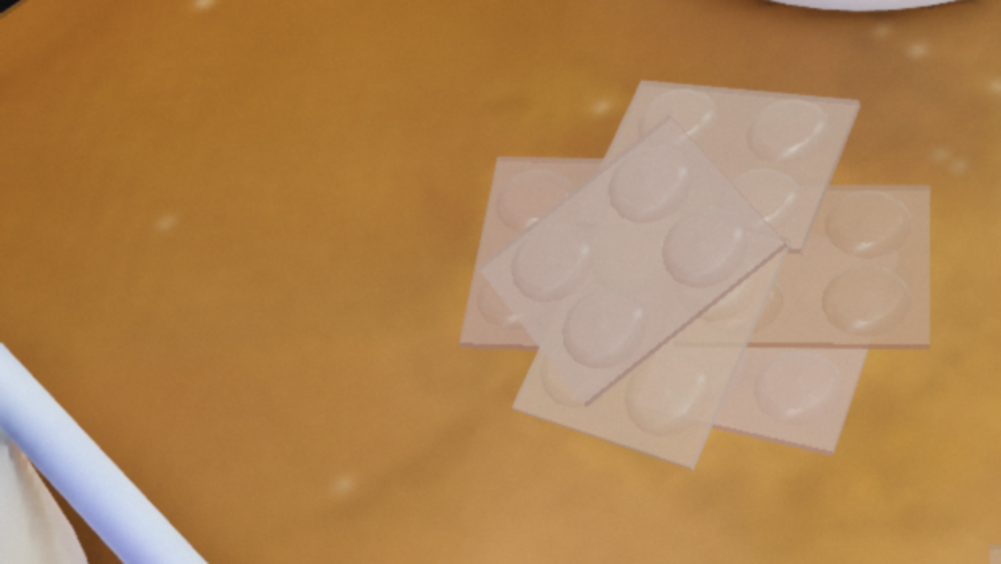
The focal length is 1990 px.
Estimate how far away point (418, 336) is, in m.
0.29
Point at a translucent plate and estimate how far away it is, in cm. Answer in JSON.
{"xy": [633, 225], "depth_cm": 27.8}
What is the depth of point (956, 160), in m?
0.30
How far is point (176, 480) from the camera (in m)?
0.28
